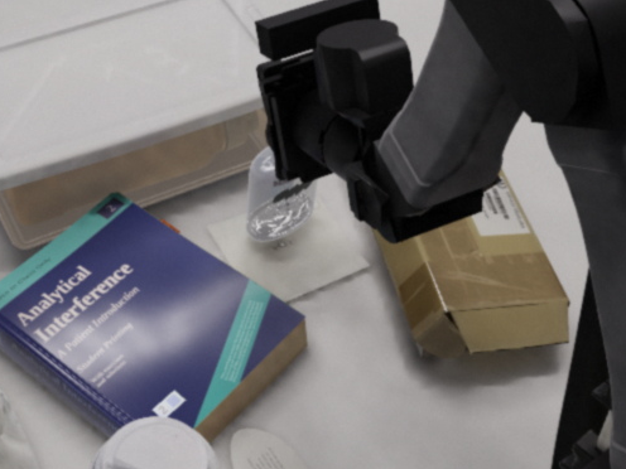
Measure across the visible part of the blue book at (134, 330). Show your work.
Physical size ≈ 19.1 cm
Endpoints: (72, 407), (202, 248)
Size in the image = √((202 − 72)² + (407 − 248)²) = 205 px
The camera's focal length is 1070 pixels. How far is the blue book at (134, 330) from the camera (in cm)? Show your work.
Distance from the camera = focal length × physical size / size in the image = 1070 × 19.1 / 205 = 99.7 cm
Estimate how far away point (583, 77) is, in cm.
45.0
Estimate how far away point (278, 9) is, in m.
1.313
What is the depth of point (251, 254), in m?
1.053
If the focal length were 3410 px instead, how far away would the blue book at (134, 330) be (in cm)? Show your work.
Distance from the camera = focal length × physical size / size in the image = 3410 × 19.1 / 205 = 317.7 cm
